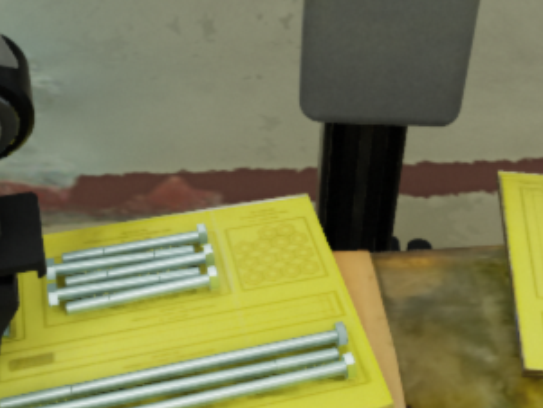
Looking at the spot at (246, 87) and the spot at (76, 304), the one further back is the spot at (246, 87).
From the lens, the long bolt near (134, 396) is about 0.61m away.
In this image, the depth of the spot at (204, 64) is roughly 2.25m.
Seen from the camera, the spot at (455, 244) lies at a depth of 1.79m.
Measured from the camera, the spot at (161, 74) is 2.21m away.
Of the spot at (154, 212) and the spot at (522, 345), the camera is closer to the spot at (522, 345).
